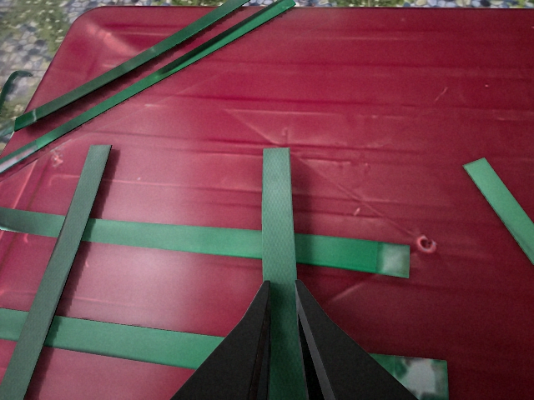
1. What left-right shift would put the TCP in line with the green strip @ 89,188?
From here, 13.1 cm to the left.
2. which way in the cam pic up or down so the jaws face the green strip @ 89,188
Up from the camera's view.
